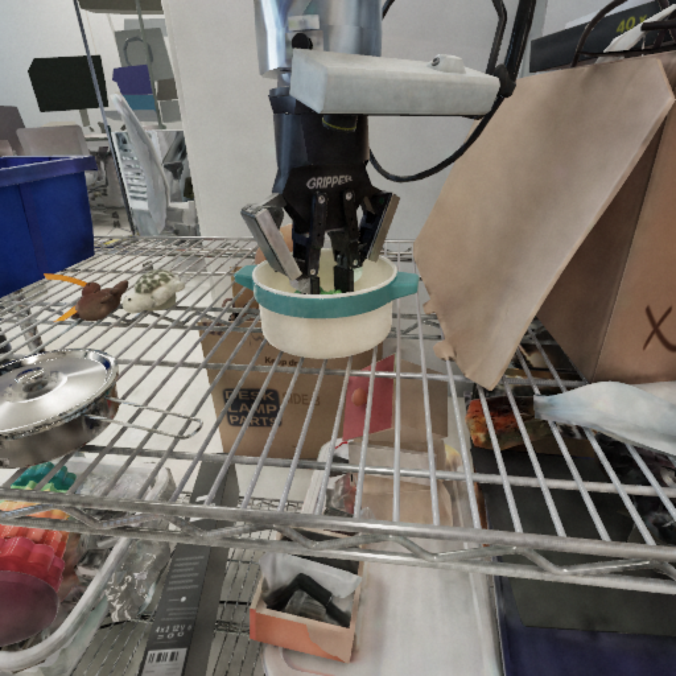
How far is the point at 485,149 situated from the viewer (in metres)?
0.49

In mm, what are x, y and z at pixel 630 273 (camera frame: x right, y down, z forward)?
(187, -41, 280)

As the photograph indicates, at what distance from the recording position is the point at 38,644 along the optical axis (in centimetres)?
59.3

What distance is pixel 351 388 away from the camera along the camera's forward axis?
2.227 ft

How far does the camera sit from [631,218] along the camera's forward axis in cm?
27.2

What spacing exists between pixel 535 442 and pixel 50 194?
1.07 meters

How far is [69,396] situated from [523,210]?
1.183 feet

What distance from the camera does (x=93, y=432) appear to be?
0.903 ft

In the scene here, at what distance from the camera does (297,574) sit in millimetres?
558

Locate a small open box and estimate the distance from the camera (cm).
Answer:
[303, 634], 52.4 cm

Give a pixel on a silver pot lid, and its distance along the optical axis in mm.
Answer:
(66, 382), 284 mm

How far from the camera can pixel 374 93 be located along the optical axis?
9.39 inches

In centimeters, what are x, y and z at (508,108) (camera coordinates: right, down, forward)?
(18.0, -24.1, 46.1)

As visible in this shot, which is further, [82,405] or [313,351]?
[313,351]

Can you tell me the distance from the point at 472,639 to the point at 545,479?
43.8 centimetres

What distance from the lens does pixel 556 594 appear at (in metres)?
0.56

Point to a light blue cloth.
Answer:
[604,408]

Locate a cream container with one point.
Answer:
(292, 322)

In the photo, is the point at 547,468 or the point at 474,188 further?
the point at 547,468

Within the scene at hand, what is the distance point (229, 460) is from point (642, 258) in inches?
11.21

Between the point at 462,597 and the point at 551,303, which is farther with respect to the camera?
the point at 462,597
